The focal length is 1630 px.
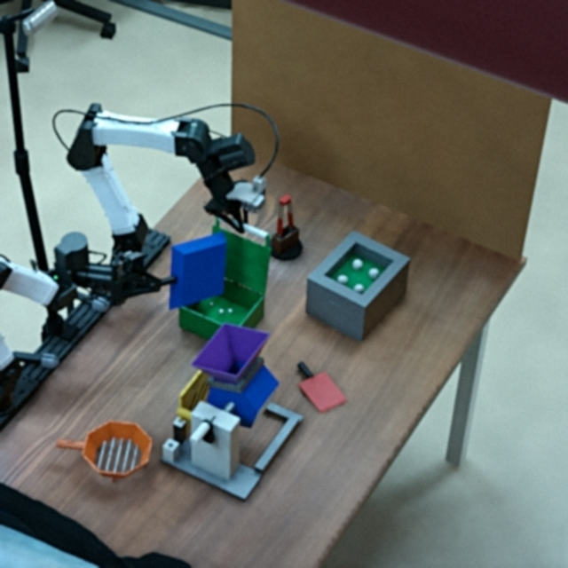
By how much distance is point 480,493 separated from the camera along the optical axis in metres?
4.333

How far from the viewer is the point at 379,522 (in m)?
4.257

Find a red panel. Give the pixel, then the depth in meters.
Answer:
[321, 386], 3.588 meters

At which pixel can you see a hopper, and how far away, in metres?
(217, 353), 3.364 metres

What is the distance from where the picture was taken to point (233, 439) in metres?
3.312

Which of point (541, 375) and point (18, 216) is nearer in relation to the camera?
point (541, 375)

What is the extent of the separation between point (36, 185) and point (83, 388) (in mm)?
1689

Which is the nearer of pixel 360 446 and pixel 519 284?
pixel 360 446

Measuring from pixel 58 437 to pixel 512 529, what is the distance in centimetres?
136.9

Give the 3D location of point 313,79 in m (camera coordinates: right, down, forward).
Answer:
(0.071, -0.487, 3.876)

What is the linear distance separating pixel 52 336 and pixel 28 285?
0.358 metres

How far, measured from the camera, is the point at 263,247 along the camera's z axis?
142.42 inches

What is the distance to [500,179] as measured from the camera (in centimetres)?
377.1

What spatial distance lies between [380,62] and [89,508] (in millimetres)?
1215

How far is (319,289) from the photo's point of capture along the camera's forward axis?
3.672m

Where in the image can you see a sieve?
(106, 433)

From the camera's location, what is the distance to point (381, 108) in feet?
12.545

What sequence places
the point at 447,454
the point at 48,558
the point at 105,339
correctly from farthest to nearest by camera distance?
the point at 447,454 > the point at 105,339 > the point at 48,558

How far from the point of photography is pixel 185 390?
11.066 ft

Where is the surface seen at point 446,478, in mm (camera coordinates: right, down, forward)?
(437, 522, 4365)

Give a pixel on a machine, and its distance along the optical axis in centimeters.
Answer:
(243, 403), 333.9 centimeters

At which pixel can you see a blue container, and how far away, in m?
(209, 252), 3.509 m
